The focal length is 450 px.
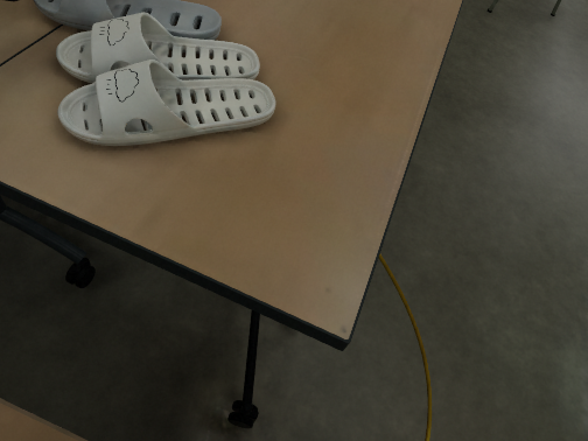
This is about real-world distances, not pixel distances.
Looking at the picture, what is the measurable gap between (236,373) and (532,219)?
119.1cm

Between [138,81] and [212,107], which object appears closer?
[138,81]

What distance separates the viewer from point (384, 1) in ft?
2.903

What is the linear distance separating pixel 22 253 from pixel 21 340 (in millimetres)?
235

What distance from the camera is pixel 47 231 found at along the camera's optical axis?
1.120 metres

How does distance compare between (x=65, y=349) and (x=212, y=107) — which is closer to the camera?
(x=212, y=107)

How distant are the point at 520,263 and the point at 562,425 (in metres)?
0.503

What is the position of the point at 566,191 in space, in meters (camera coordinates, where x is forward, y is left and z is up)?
(1.750, -1.083, 0.114)

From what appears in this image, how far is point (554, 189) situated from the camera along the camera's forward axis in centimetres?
174.5

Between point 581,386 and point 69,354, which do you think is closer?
point 69,354

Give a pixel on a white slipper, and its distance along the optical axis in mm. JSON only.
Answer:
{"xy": [113, 40], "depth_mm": 584}

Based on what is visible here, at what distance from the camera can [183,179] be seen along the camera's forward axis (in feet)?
1.803

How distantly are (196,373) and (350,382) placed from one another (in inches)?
15.27

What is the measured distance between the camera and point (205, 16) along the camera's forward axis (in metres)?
0.711

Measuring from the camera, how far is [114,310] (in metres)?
1.176

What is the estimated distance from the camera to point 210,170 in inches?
22.20

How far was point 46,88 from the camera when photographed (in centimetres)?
59.0

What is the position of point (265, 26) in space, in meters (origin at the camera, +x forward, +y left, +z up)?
(0.759, 0.048, 0.330)
